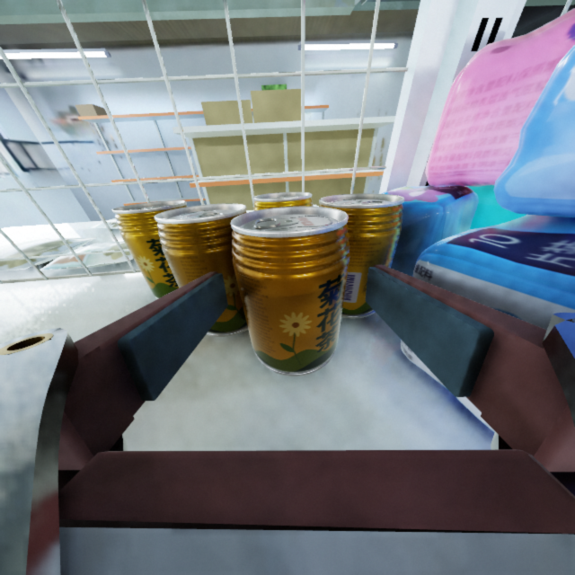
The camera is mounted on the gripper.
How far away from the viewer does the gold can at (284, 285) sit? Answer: 76 mm.
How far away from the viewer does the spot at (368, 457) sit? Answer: 18 mm.
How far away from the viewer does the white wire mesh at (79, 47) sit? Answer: 146 mm.
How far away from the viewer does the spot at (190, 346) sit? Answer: 65 mm.
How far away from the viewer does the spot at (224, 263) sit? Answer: 113 mm.
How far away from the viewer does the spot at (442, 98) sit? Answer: 164 mm.
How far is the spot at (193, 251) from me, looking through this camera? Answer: 106 mm.
